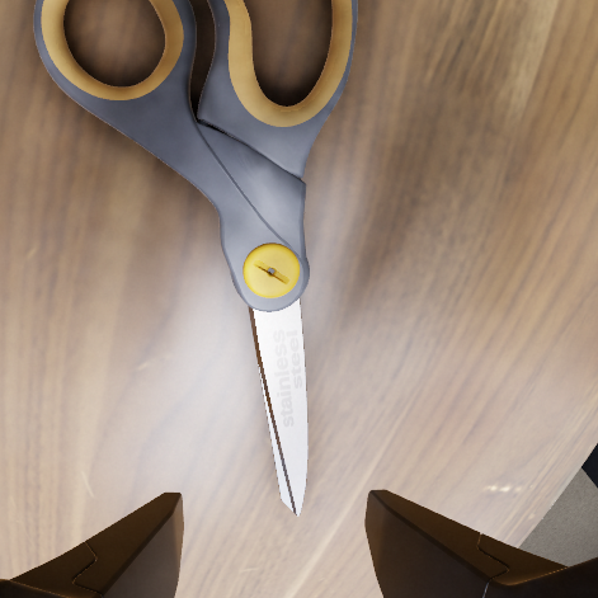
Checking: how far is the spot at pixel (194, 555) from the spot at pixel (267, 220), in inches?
Best guess: 6 in.

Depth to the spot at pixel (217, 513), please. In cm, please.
17 cm or so.

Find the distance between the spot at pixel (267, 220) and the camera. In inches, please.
I'd estimate 5 in.

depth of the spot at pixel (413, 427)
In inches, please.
Roughly 7 in from the viewpoint.

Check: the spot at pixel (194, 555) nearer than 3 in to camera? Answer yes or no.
no

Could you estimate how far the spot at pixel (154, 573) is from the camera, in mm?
Roughly 69 mm.

